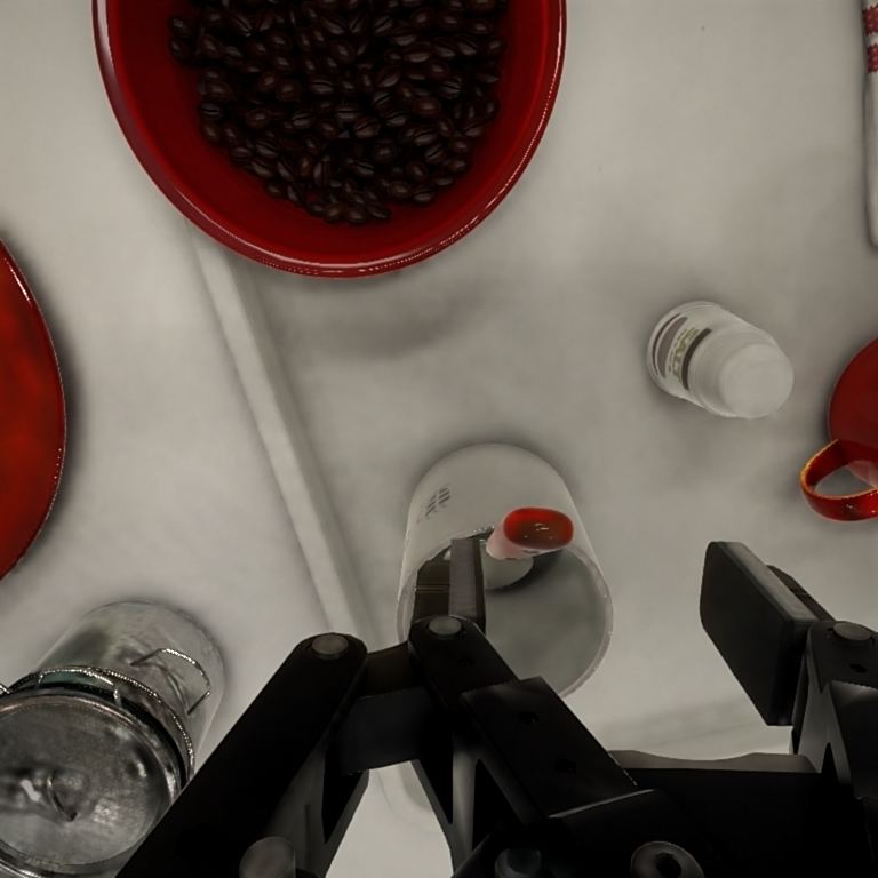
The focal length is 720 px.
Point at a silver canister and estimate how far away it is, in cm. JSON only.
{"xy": [186, 680], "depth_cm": 34.6}
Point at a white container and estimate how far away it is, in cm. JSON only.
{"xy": [715, 354], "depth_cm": 27.6}
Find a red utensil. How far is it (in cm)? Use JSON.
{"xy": [533, 528], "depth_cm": 18.0}
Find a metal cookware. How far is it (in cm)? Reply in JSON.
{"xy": [42, 697], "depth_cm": 29.1}
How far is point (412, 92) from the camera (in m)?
0.28
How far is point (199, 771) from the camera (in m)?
0.09
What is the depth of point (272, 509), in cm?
36.5
